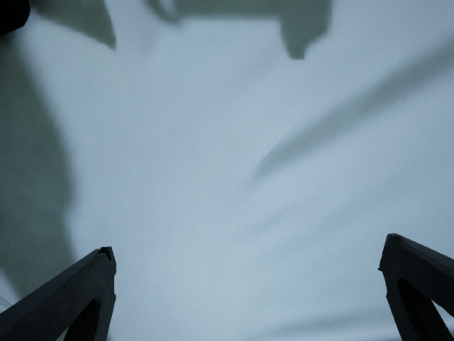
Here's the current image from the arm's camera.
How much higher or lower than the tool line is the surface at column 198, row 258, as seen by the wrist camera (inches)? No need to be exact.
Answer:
4 down
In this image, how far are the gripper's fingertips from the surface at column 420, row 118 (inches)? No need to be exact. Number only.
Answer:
5
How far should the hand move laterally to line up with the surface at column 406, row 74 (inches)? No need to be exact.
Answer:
3 right
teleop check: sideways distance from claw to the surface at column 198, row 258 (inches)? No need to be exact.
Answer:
1 left
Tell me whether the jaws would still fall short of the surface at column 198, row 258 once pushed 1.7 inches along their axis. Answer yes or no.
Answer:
yes
